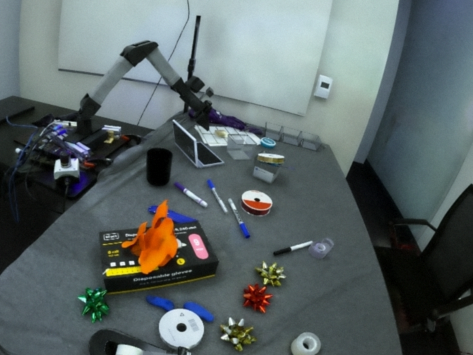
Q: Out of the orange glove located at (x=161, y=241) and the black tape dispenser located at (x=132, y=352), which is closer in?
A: black tape dispenser
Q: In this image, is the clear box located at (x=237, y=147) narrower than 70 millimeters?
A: no
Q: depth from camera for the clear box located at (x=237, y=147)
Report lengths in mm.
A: 1004
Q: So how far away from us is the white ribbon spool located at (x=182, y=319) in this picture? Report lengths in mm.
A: 395
